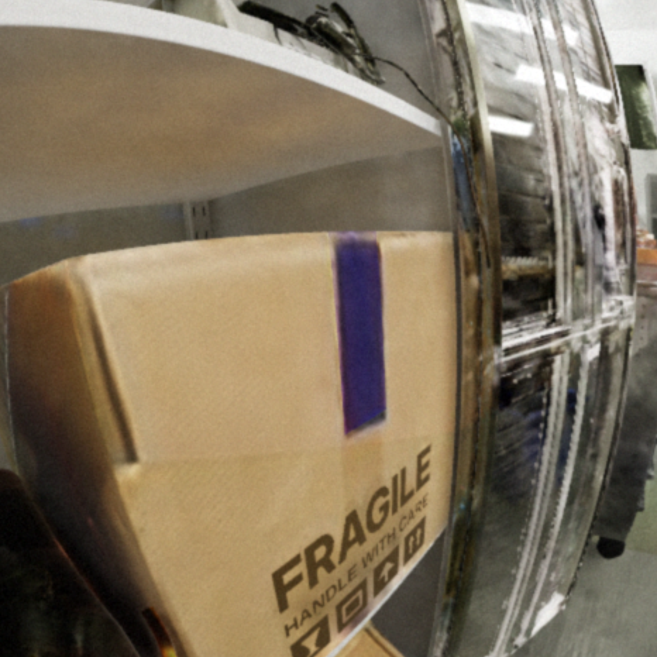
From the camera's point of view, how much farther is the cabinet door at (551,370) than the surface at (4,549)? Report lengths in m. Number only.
0.280
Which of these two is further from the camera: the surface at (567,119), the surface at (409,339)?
surface at (567,119)
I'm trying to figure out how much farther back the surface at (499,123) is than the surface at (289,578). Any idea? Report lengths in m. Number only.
0.143
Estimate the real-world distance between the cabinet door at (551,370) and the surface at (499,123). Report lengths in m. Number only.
0.287
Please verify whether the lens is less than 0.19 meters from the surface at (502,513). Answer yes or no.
No.
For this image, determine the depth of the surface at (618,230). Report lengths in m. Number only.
0.511
